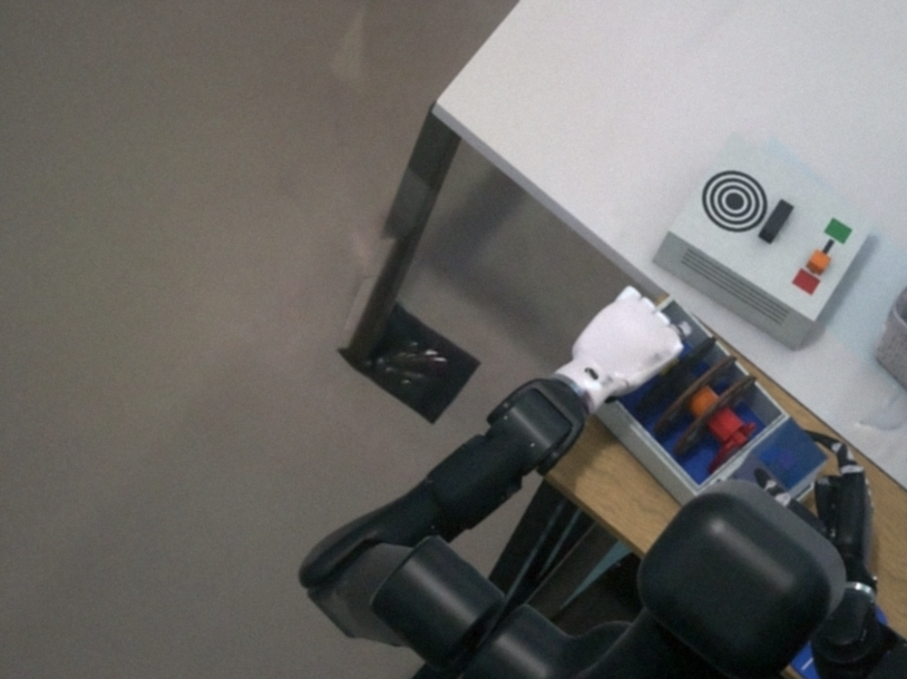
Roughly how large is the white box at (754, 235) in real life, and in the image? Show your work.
Physical size ≈ 17.1 cm
Edge pixels: (690, 195), (835, 286)
Size in pixels = √((835 - 690)² + (286 - 195)²) = 171 px
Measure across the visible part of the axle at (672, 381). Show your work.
Physical size ≈ 10.7 cm
Edge pixels: (638, 413), (717, 340)
Size in pixels = √((717 - 638)² + (413 - 340)²) = 108 px
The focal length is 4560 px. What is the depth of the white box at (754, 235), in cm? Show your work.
Depth = focal length × physical size / size in pixels = 4560 × 17.1 / 171 = 456.0 cm
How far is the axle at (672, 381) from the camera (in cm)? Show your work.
Depth = focal length × physical size / size in pixels = 4560 × 10.7 / 108 = 451.8 cm
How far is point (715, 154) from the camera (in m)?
4.70
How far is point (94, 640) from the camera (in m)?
5.16
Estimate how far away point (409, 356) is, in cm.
537.0
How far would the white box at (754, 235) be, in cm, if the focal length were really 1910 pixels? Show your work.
Depth = focal length × physical size / size in pixels = 1910 × 17.1 / 171 = 191.0 cm
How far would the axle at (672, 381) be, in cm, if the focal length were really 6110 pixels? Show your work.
Depth = focal length × physical size / size in pixels = 6110 × 10.7 / 108 = 605.3 cm
